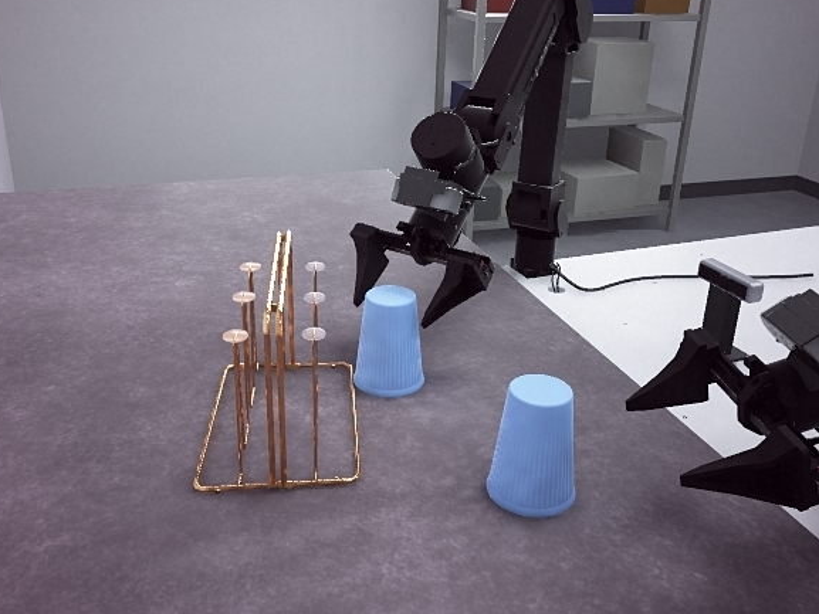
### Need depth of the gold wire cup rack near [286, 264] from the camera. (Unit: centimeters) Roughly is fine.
78 cm.

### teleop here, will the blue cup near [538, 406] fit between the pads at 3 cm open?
No.

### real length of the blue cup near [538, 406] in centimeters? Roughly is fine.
12 cm.

